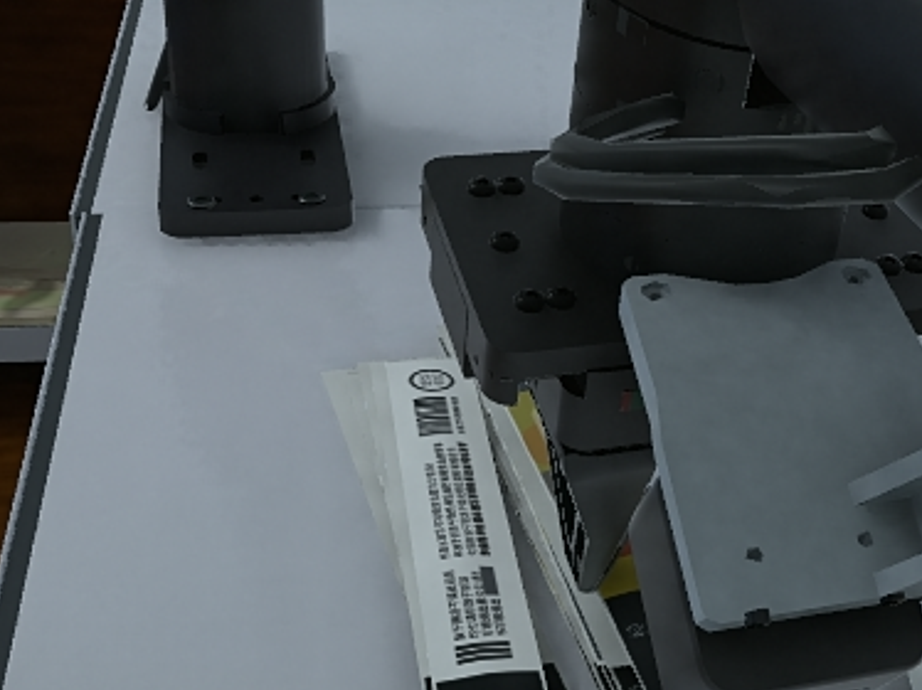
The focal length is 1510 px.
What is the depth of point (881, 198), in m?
0.184
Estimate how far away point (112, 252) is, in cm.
53.5
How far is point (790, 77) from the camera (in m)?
0.220
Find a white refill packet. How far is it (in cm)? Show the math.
Location: (481, 669)
Edges: (416, 582), (517, 568)
Apparent size = √((517 - 416)² + (582 - 568)²) = 102 px
True size ≈ 2.6 cm
Depth = focal length × true size / apparent size = 1510 × 2.6 / 102 = 38.5 cm
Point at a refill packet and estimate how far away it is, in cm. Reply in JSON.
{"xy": [383, 516], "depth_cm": 41.7}
